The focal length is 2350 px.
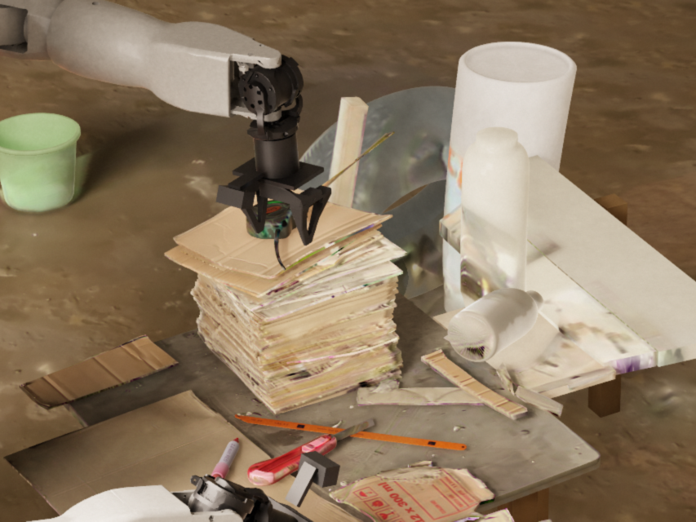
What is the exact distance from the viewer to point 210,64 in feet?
9.88

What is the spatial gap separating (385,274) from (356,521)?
411 mm

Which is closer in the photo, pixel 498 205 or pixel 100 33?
pixel 100 33

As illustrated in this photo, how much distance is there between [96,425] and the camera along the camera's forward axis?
3184mm

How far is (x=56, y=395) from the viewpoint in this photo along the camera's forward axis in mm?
3261

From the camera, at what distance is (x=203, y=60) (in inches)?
118.59

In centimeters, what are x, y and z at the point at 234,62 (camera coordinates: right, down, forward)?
(-14.9, -26.1, 309.0)

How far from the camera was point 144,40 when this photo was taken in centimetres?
305.9

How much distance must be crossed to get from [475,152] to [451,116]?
0.73m

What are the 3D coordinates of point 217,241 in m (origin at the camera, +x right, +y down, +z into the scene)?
(-0.183, -0.027, 3.290)

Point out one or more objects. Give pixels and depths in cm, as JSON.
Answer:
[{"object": "red utility knife", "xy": [281, 471], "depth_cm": 305.6}, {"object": "green bucket", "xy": [49, 167], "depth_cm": 467.8}, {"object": "cardboard scrap", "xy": [452, 396], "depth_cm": 323.1}, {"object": "translucent whitish container", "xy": [480, 274], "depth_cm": 338.6}]

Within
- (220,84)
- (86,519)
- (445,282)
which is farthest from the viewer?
(445,282)

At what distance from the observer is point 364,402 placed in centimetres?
322.7

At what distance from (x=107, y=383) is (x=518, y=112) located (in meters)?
0.94

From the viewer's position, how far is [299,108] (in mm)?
3069

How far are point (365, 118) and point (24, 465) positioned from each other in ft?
3.03

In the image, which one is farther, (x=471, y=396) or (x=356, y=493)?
(x=471, y=396)

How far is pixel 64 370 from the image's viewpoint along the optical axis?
332.1 centimetres
